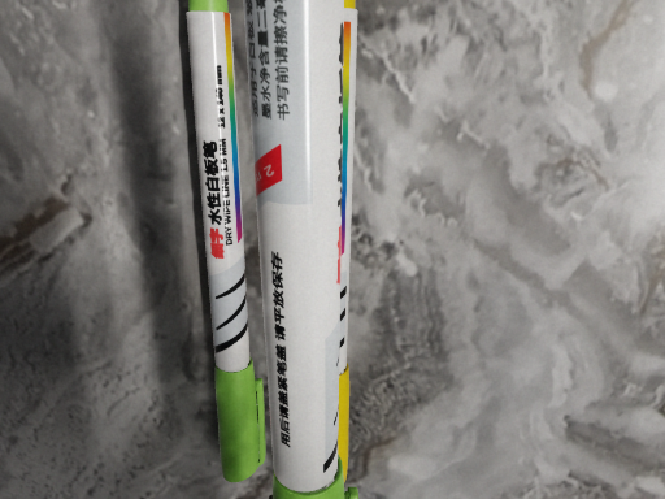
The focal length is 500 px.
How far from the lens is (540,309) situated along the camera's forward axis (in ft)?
0.456

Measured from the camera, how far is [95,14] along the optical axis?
0.121m

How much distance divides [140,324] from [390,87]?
3.97 inches

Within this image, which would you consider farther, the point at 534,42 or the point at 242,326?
the point at 242,326

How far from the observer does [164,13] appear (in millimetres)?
120

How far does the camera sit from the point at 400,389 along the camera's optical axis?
0.501ft

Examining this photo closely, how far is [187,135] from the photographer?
0.426 ft

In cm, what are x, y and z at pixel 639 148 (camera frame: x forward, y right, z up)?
(12.1, 7.5, 2.4)

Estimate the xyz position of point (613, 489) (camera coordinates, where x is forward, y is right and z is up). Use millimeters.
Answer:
(159, 90, -77)

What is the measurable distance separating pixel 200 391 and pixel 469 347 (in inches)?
3.36

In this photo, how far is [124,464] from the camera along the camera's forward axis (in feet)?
0.572

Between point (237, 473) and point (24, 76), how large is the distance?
0.127 metres

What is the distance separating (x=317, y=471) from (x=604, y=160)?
4.00 inches

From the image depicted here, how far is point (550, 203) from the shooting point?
5.04 inches

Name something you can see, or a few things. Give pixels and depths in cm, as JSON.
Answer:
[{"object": "white pen", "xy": [291, 221], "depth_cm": 5.5}]

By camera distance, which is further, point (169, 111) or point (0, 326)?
point (0, 326)

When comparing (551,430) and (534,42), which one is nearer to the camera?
(534,42)

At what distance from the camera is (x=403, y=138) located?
0.125 meters
